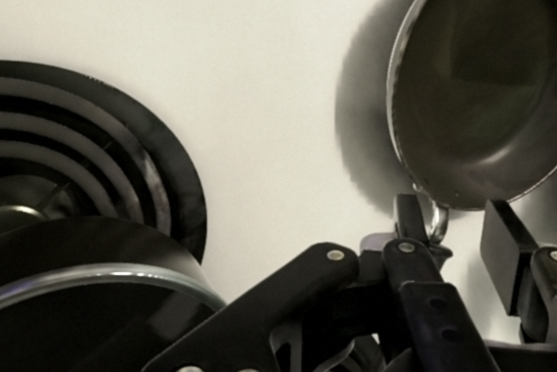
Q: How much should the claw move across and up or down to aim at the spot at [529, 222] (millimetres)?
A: right by 129, then down by 128
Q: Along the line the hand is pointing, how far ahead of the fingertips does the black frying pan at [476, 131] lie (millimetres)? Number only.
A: 211
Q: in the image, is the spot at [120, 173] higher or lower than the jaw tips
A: higher
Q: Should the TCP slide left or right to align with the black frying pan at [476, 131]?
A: right
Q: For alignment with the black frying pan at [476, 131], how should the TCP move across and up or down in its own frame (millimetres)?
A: right by 60, then down by 24
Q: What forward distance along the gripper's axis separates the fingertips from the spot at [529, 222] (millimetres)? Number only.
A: 266
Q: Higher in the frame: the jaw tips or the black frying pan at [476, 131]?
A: the black frying pan at [476, 131]
